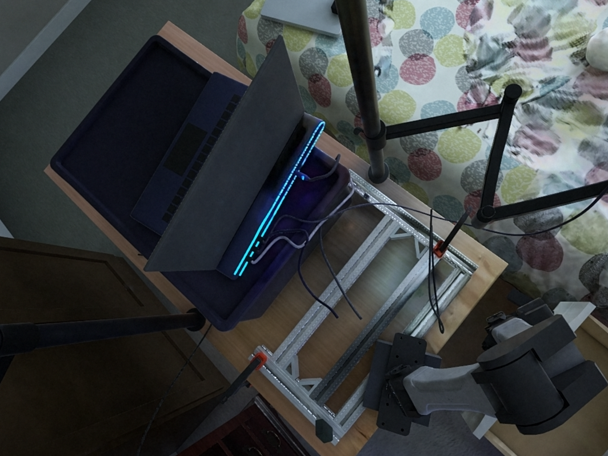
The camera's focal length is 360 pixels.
Query: Compute the norm of the vector from the laptop at pixel <208, 172> to the spot at pixel <321, 12>.
Result: roughly 108.7 cm
Query: What's the distance to the laptop at pixel <208, 172> from the camera position?
Result: roughly 49.0 cm
Query: Camera distance of the spot at pixel <486, 41>?
Result: roughly 116.2 cm
Query: How far is the spot at pixel <469, 95> to the spot at pixel <69, 333>?
Result: roughly 120.7 cm
